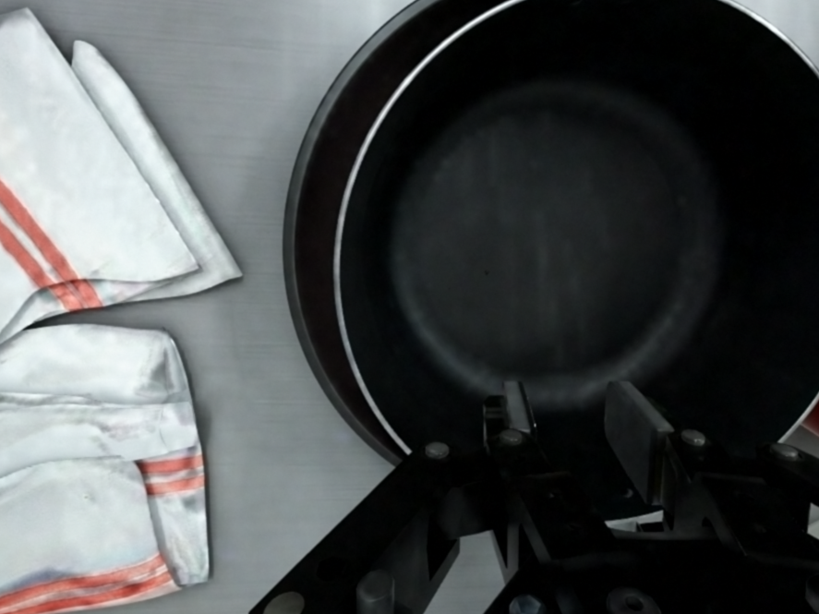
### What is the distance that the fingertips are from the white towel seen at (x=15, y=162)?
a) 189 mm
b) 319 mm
b)

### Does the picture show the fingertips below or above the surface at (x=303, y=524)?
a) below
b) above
b)

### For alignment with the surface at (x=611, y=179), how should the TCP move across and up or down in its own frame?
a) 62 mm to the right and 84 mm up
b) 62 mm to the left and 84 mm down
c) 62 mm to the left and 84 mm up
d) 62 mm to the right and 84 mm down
a)

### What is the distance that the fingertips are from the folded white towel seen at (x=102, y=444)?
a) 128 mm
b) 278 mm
b)

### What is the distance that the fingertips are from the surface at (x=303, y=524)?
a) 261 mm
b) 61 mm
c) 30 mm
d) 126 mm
a)

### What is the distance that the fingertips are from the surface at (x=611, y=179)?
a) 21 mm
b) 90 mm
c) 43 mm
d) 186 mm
d)

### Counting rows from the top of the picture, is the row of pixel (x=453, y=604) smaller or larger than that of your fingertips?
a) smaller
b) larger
b)

